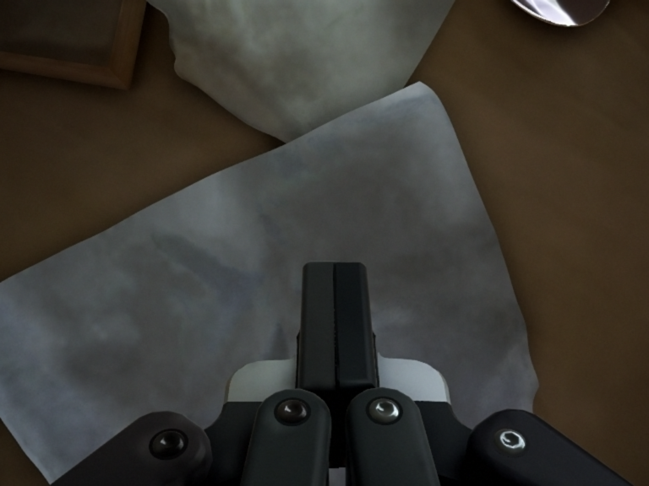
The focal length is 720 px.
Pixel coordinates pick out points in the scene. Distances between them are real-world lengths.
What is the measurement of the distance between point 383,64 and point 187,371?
0.396ft

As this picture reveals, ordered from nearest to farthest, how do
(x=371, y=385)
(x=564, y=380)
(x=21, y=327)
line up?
1. (x=371, y=385)
2. (x=21, y=327)
3. (x=564, y=380)

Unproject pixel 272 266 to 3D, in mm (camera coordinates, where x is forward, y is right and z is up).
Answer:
(229, -17, -7)

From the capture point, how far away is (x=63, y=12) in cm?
22.4

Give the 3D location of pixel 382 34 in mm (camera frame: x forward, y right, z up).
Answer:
(240, 19, 70)

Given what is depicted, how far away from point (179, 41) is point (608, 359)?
0.171 metres

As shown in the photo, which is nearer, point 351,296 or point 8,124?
point 351,296

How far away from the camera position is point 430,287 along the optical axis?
225 millimetres

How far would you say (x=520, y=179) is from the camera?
245 millimetres

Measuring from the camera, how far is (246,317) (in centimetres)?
23.1

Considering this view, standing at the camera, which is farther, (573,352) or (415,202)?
(573,352)

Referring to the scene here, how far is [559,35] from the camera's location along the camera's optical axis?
0.247 metres

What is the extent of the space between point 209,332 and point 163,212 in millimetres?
42

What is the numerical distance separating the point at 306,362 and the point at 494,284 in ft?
0.376

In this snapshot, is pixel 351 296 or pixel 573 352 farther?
pixel 573 352

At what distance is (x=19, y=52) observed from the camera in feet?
0.733

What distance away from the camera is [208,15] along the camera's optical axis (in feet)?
0.671

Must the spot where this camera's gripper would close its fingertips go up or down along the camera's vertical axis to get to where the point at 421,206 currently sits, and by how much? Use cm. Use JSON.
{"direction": "up", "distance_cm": 2.3}

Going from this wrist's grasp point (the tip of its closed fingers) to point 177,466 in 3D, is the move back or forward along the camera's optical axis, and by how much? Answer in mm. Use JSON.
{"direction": "back", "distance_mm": 52}

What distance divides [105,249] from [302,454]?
0.134 m

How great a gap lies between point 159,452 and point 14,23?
172 mm

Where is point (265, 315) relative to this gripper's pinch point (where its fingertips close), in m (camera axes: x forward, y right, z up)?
(0.076, -0.021, -0.012)

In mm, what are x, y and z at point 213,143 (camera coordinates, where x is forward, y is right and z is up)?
(246, -38, 34)

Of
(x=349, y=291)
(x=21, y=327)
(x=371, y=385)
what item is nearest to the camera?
(x=371, y=385)

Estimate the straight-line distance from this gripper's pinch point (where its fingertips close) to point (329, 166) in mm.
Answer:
72

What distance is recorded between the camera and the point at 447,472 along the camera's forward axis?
10.8 centimetres

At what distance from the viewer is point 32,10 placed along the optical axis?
22.4 cm
